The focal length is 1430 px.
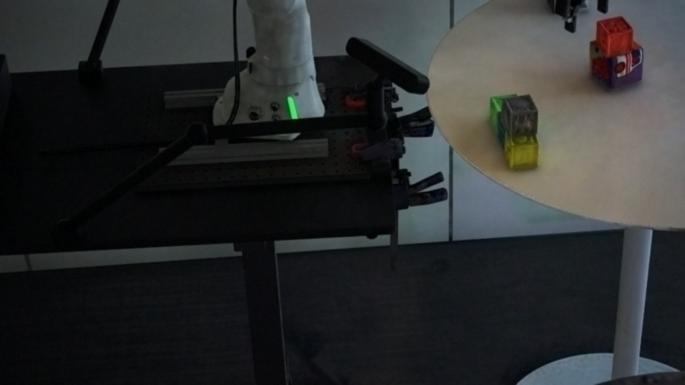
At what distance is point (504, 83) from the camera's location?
288.2cm

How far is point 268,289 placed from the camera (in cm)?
309.1

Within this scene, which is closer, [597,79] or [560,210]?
[560,210]

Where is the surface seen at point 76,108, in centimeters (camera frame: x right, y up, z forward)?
(-55.8, 17.6, 299.5)

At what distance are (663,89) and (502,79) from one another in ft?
1.056

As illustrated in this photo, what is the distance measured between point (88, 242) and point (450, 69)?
2.712 ft

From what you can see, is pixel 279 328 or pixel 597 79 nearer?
pixel 597 79

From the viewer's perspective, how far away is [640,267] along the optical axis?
313.0 cm

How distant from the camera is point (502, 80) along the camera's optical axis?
113.86 inches

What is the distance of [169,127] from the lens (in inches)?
114.33

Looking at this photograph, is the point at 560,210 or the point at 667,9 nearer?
the point at 560,210

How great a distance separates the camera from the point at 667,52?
2950 mm

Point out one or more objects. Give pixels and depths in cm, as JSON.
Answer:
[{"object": "red block", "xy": [614, 36], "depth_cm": 277.6}, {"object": "gray block", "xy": [520, 111], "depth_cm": 261.3}, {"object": "yellow block", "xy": [518, 158], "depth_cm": 264.4}, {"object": "picture cube", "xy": [607, 71], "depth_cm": 282.7}]

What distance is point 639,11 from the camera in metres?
3.083

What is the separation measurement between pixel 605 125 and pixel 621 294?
58.4 cm

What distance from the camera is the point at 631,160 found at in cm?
266.5

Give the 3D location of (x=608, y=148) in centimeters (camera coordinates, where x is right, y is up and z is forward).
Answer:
(50.3, 8.3, 269.6)

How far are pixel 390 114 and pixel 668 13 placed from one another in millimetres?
651
